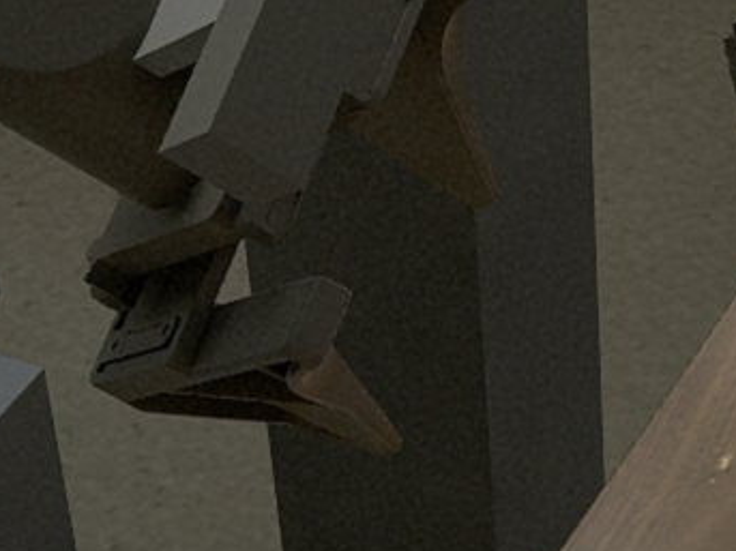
which farther the point at (273, 356) or the point at (674, 9) - The point at (674, 9).
the point at (460, 434)/the point at (337, 391) closer to camera - The point at (337, 391).
the point at (314, 472) camera distance - 1.71 m.
the point at (119, 365) z-depth - 0.78 m.
depth at the point at (520, 322) - 1.63 m.
point-to-point distance the point at (674, 9)–the point at (337, 391) - 2.22 m.
3D dist the point at (119, 365) to the point at (273, 356) - 0.08 m.
